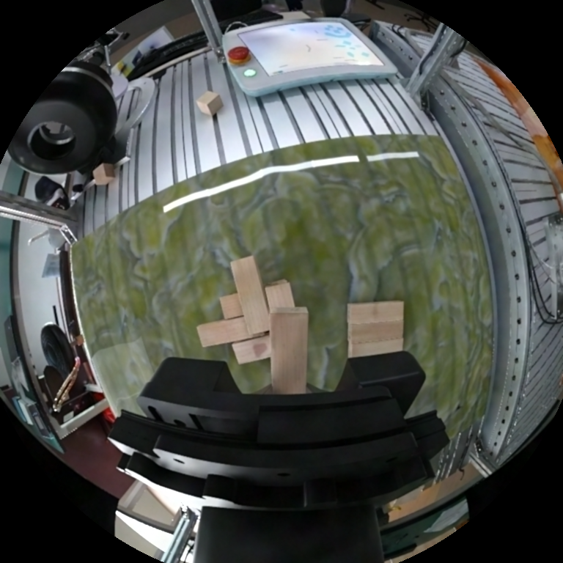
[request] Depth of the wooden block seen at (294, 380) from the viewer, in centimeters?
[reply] 13 cm
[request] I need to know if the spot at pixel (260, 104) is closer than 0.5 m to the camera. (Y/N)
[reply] Y
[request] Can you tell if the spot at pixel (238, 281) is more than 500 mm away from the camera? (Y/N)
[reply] N
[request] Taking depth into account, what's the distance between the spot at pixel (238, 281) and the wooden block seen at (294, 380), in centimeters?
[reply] 11 cm
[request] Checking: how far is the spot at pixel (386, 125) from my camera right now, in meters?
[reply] 0.26 m
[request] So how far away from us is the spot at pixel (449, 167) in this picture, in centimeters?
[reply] 25 cm
